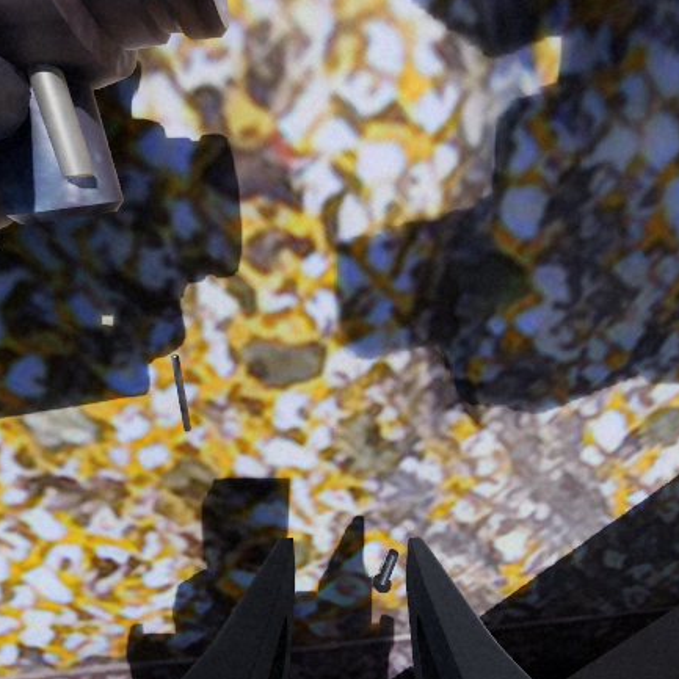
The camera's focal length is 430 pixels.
Input: Looking at this photo, what's the depth of the spot at pixel (673, 203)?
Output: By my estimate, the spot at pixel (673, 203) is 12.1 centimetres from the camera.
Input: Let me know the depth of the spot at pixel (210, 113).
Output: The spot at pixel (210, 113) lies at roughly 10.5 centimetres from the camera.
Input: Range to the spot at pixel (474, 624)?
Output: The photo places the spot at pixel (474, 624) at a depth of 6.9 centimetres.
Input: Depth estimate for the spot at pixel (141, 72), please.
Output: By my estimate, the spot at pixel (141, 72) is 10.1 centimetres from the camera.
